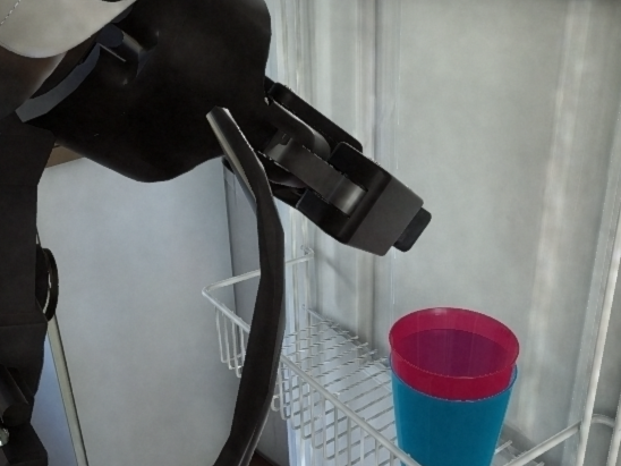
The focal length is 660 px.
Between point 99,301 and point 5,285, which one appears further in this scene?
point 99,301

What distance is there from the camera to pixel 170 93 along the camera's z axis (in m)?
0.183

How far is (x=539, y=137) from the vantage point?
378mm

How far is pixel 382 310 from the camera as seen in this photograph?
0.563m

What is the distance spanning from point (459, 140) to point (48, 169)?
803 millimetres

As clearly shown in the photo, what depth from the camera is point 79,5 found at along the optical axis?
14.4 centimetres

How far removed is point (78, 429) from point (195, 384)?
0.255m

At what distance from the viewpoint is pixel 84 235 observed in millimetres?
1127

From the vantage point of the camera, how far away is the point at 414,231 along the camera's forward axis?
298 mm

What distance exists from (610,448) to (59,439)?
1130 millimetres

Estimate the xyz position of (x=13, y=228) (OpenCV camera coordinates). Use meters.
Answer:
(-0.074, -0.001, 0.167)

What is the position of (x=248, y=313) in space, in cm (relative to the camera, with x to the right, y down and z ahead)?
(-12.9, 16.9, 139.1)

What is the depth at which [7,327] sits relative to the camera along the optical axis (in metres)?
0.149

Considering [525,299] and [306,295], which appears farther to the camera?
[306,295]

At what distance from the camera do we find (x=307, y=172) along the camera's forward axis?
0.210 metres

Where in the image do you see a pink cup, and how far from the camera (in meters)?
(426, 364), 0.434 meters

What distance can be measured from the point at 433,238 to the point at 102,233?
2.650ft

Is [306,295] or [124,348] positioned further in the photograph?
[124,348]
